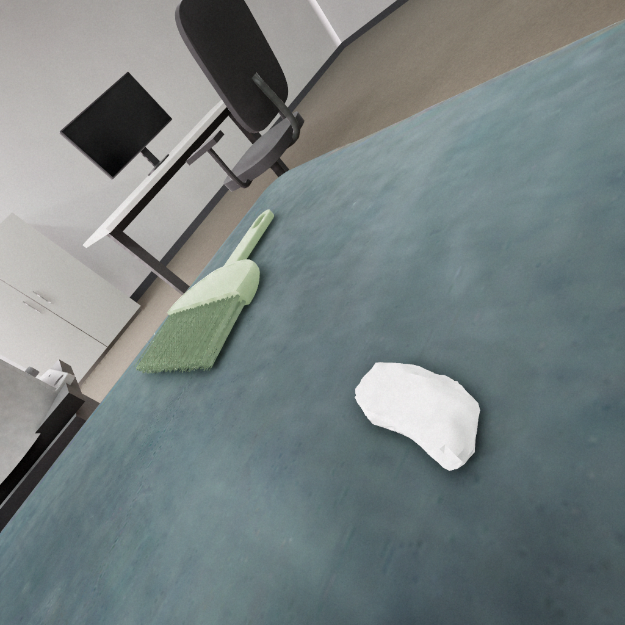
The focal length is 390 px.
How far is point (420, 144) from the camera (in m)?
0.29
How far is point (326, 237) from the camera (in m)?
0.30
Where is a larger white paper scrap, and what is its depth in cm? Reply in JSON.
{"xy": [452, 439], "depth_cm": 11.9}
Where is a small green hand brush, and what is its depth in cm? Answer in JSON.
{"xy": [206, 299], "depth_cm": 33.1}
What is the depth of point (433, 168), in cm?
25.8
